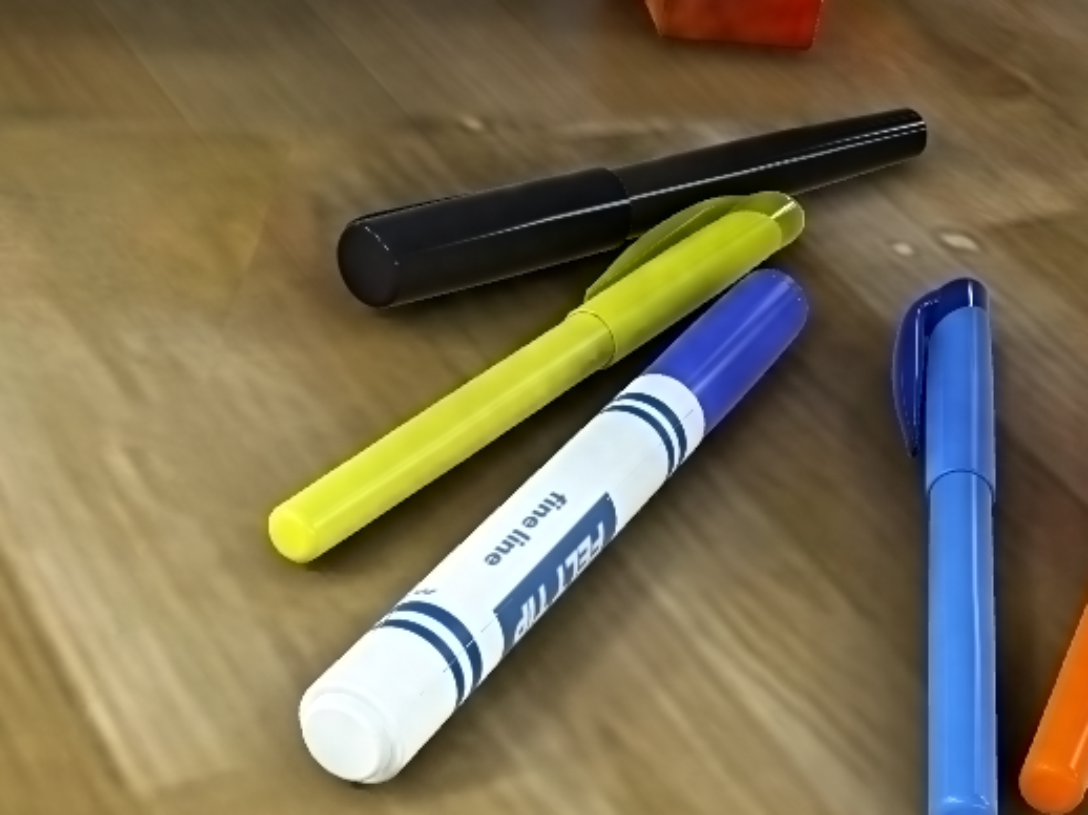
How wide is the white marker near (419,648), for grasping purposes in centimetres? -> Something like 1.4 cm.
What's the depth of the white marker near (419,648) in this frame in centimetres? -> Depth: 28.0 cm.
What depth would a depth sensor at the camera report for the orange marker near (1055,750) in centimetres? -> Maybe 29.4 cm.
